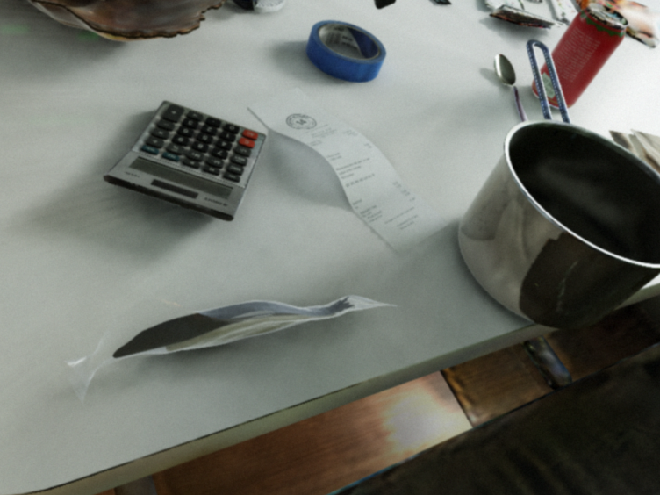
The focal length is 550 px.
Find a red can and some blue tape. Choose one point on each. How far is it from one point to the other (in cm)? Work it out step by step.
Red can: at (588, 32), depth: about 68.3 cm
Blue tape: at (371, 51), depth: about 69.1 cm
Difference in the image plane: about 26.8 cm
Depth difference = 69.1 - 68.3 = 0.8 cm
Distance = sqrt(difference in the image plane^2 + depth difference^2) = sqrt(26.8^2 + 0.8^2) = 26.8 cm
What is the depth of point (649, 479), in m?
0.673
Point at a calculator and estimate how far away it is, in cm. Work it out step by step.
Pixel: (185, 173)
Edge pixels: (135, 140), (249, 180)
Size in the image = sqrt((249 - 135)^2 + (180 - 140)^2) = 121 px
True size: about 10.2 cm
Depth = focal length * true size / size in the image = 550 * 10.2 / 121 = 46.4 cm
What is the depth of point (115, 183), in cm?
41.4
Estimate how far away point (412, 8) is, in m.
0.848
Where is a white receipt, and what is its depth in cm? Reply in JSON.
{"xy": [377, 181], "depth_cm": 53.9}
